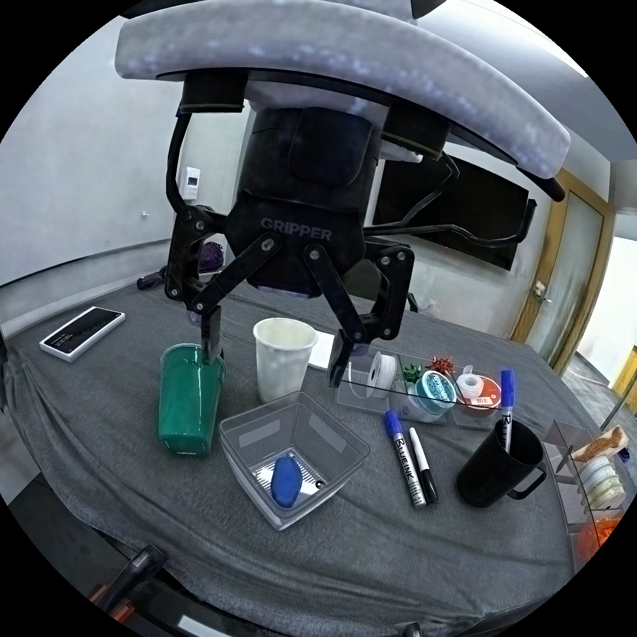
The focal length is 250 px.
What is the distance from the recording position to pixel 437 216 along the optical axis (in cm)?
165.0

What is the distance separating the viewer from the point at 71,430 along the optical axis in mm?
187

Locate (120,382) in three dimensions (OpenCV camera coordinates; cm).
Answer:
(-31.3, 10.2, 30.0)

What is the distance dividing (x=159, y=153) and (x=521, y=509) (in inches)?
47.29

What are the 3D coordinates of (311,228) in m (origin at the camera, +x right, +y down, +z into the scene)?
(-0.004, -0.048, 0.129)

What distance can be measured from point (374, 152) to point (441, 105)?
72 millimetres

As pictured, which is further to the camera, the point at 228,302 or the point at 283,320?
the point at 228,302

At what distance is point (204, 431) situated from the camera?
0.745ft

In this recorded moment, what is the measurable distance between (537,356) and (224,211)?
1.534 metres

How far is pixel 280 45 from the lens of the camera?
3.0 cm

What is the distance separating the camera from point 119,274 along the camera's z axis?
23.67 inches

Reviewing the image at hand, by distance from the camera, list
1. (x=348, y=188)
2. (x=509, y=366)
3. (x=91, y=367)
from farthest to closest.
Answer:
(x=509, y=366), (x=91, y=367), (x=348, y=188)

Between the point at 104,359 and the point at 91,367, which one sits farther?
the point at 104,359

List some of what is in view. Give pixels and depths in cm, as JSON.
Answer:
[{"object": "green cup", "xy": [191, 389], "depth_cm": 25.2}, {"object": "clear container", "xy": [273, 433], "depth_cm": 24.7}, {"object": "flat rectangular slab", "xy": [82, 334], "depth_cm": 34.7}, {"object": "white cup", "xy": [278, 359], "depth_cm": 30.3}, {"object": "black mug", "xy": [492, 476], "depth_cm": 19.7}]

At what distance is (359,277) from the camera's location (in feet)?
5.164

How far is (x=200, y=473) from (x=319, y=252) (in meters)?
0.264

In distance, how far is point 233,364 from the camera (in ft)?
1.399

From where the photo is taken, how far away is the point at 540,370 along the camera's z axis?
0.631 metres
